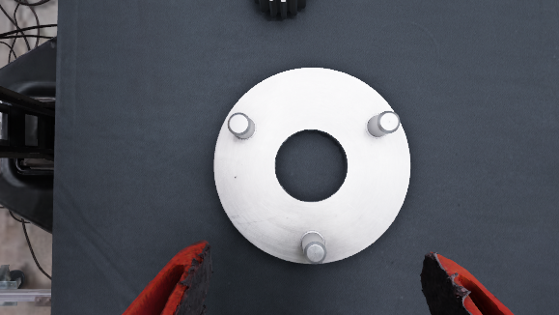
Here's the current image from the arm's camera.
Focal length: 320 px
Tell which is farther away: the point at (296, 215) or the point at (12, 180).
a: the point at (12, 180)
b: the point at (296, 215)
a: the point at (12, 180)

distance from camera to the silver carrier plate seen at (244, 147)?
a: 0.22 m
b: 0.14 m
a: 0.22 m

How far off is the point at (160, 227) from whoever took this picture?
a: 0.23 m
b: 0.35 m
a: 0.23 m

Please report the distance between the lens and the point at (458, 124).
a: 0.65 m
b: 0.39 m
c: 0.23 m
c: 0.23 m

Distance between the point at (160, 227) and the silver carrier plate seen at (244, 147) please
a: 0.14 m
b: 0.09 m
b: 0.09 m

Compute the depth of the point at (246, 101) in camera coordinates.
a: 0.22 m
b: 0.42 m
a: 0.22 m

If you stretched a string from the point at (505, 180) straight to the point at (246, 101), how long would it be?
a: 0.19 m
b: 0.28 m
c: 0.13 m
a: 0.19 m

